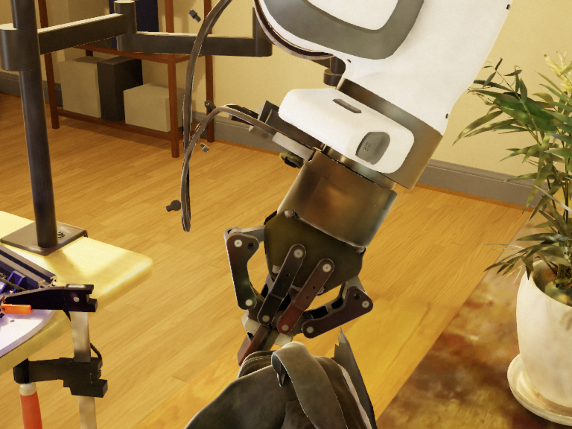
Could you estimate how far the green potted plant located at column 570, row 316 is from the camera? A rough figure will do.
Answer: 0.86 m
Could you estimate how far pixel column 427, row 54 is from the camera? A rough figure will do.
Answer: 0.50 m
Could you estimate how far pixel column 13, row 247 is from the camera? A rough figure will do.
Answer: 1.04 m
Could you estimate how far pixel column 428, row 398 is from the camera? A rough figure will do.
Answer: 0.97 m
